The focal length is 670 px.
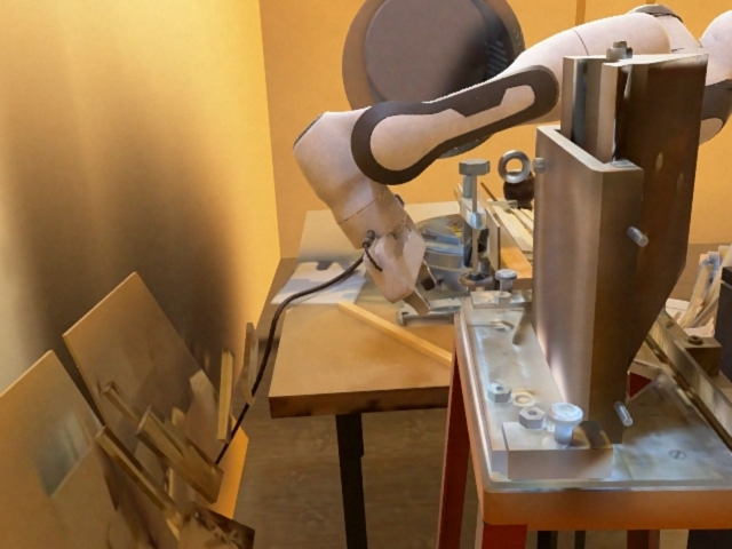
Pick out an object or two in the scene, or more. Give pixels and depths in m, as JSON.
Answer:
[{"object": "pale wood molding", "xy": [431, 351], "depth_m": 1.026}]

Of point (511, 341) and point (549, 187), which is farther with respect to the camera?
point (511, 341)

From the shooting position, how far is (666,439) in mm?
550

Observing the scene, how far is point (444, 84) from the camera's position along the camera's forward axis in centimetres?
122.0

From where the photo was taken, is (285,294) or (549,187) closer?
(549,187)

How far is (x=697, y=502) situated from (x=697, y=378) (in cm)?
12.3

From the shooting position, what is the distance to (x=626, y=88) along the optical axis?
1.619 feet

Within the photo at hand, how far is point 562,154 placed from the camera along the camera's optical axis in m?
0.573

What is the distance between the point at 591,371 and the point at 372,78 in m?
0.832

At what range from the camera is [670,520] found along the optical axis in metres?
0.510

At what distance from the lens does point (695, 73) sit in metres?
0.542

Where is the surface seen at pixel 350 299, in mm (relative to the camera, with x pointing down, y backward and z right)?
(47, -1268, -29)

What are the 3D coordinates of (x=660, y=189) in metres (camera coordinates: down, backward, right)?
(-0.069, -0.544, 0.240)

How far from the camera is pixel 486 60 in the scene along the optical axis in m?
1.206

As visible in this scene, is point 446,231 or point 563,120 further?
point 446,231

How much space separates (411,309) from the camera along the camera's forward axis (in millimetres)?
1165

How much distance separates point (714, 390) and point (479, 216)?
0.507 m

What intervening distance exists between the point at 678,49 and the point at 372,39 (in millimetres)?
523
